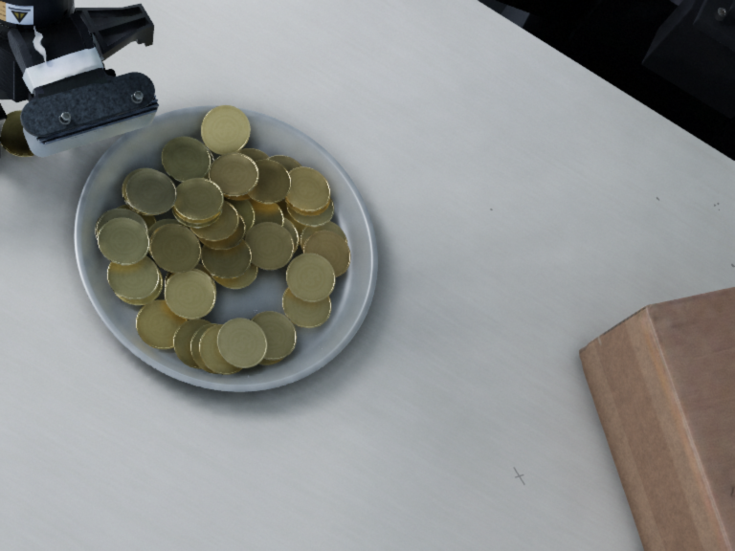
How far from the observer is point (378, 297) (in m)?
1.121

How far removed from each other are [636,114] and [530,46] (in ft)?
0.309

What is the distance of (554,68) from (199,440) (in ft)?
1.315

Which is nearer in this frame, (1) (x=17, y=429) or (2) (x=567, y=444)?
(1) (x=17, y=429)

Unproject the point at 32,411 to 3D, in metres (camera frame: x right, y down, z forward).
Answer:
(-0.206, 0.084, 1.023)

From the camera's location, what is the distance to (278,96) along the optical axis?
1156mm

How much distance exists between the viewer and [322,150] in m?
1.129

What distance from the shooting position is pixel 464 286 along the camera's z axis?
1143 mm

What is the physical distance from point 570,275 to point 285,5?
0.917ft

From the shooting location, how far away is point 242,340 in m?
1.070

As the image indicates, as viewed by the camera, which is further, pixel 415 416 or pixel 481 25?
pixel 481 25

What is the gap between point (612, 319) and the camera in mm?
1168

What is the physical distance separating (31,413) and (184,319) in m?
0.116

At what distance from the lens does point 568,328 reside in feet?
3.788

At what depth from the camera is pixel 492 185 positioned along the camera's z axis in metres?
1.180

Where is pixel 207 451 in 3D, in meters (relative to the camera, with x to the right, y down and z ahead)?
(-0.101, 0.111, 1.046)

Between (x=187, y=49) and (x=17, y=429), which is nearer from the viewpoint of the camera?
(x=17, y=429)
